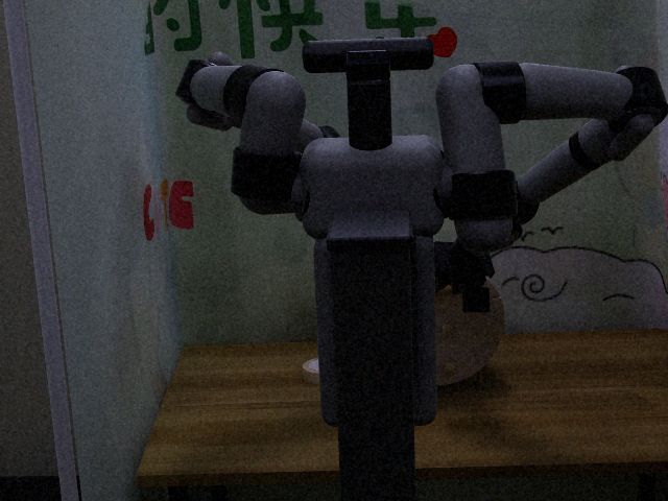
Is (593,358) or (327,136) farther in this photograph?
(593,358)

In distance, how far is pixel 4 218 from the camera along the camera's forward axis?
3.23 metres

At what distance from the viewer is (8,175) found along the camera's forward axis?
319.6 centimetres

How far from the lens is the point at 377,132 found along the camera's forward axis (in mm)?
1683

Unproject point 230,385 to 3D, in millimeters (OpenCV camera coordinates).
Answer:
(-196, 255, 2336)

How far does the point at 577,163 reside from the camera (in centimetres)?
187.9

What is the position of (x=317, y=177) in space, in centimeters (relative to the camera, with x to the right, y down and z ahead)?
(-2.2, -9.9, 169.2)

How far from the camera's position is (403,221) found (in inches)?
63.85

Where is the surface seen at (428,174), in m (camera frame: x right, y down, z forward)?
(0.129, -0.103, 1.684)

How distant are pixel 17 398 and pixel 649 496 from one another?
1.74 metres

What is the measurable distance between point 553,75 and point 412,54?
201 millimetres

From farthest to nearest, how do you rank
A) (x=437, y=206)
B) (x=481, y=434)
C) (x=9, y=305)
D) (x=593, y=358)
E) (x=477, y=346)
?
(x=9, y=305) > (x=593, y=358) > (x=477, y=346) > (x=481, y=434) > (x=437, y=206)

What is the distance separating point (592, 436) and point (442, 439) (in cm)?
25.1

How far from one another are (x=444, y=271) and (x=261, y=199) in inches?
19.10

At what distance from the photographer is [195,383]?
7.717ft

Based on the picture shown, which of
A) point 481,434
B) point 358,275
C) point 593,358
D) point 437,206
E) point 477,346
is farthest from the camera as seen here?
point 593,358

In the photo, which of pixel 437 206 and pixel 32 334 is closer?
pixel 437 206

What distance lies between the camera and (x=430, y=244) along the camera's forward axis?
1.72 meters

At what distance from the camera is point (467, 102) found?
1.67 m

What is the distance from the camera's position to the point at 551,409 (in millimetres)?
2176

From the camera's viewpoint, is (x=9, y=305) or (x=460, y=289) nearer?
(x=460, y=289)

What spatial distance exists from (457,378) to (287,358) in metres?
0.38

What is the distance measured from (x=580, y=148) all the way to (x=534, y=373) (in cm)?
60.8
